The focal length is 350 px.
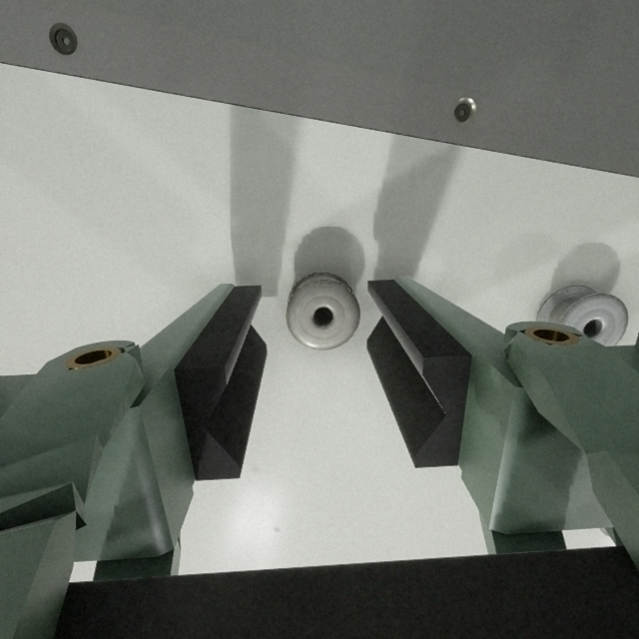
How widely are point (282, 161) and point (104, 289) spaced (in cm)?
6.8

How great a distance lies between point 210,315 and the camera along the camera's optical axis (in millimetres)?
74

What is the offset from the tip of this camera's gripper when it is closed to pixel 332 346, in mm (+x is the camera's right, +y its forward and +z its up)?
(5, 4, -9)

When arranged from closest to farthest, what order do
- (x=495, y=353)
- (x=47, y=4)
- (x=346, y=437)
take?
(x=495, y=353), (x=47, y=4), (x=346, y=437)

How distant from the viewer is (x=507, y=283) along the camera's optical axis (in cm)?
11.5

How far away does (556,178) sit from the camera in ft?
0.342

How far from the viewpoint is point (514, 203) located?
106 millimetres

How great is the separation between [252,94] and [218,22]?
0.056 ft

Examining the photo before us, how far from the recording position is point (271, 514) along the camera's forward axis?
144 millimetres

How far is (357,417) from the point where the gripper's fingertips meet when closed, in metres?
0.048

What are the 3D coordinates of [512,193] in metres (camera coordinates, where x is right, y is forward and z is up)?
(0.058, 0.105, 0.038)

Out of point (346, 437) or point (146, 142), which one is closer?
point (146, 142)

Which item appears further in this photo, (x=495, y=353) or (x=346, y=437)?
(x=346, y=437)

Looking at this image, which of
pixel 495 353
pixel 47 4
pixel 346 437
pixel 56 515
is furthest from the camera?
pixel 346 437

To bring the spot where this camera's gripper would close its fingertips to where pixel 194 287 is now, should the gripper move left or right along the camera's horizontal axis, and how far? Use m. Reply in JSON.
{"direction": "left", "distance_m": 0.039}

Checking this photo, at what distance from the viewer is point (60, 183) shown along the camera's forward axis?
9.9cm

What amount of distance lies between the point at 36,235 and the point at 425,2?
0.124 meters

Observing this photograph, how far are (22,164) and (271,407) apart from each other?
0.103 m

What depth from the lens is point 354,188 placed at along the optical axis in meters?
0.103

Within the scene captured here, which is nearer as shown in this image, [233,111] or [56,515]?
[56,515]

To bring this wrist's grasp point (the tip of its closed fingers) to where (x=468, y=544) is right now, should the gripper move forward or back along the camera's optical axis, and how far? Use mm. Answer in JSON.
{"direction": "forward", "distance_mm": 52}

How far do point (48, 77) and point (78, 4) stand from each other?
0.74 inches

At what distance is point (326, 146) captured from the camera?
9.9 cm

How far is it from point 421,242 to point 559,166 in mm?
44

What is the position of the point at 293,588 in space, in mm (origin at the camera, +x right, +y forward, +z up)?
(-2, 22, -17)

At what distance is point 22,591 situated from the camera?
0.058ft

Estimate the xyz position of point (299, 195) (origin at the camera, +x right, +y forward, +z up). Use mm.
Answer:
(-6, 103, 36)
